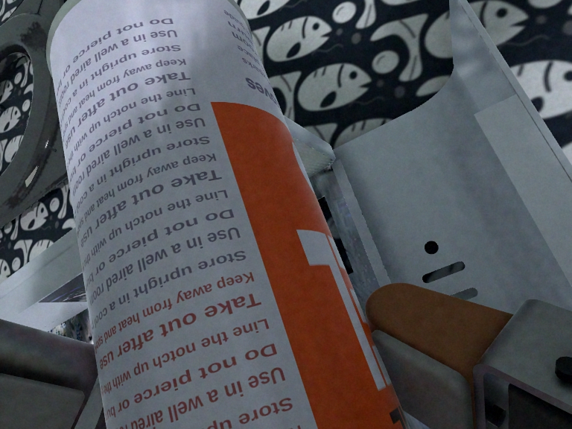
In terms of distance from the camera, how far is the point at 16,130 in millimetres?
426

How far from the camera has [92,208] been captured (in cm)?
9.6

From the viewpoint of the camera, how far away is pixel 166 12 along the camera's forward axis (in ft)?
0.362

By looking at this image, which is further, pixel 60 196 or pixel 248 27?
pixel 60 196

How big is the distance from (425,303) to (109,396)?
0.071 m

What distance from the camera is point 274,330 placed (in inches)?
3.12

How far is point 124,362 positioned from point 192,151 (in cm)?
4.5

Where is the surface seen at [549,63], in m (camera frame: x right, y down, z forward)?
(0.109, -0.063, 0.178)

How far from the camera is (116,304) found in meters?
0.086

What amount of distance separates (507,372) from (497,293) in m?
0.110

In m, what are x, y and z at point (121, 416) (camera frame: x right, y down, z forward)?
(-0.031, 0.038, 0.081)

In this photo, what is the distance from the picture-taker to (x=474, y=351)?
0.086 metres

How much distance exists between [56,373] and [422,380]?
0.079 metres

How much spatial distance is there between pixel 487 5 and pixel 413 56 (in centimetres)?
3.7

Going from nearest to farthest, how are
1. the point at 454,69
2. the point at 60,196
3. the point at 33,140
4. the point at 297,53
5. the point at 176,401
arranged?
the point at 176,401 < the point at 454,69 < the point at 297,53 < the point at 33,140 < the point at 60,196

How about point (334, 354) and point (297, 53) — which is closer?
point (334, 354)

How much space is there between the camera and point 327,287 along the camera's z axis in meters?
0.091

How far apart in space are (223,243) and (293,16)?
0.694ft

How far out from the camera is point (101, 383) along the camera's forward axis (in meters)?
0.090

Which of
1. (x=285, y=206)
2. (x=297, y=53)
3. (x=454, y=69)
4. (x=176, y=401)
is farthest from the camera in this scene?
(x=297, y=53)

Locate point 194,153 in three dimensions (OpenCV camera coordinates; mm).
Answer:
(-20, -13, 93)

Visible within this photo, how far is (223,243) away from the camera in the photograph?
0.279 ft

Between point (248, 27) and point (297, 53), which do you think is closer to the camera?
point (248, 27)
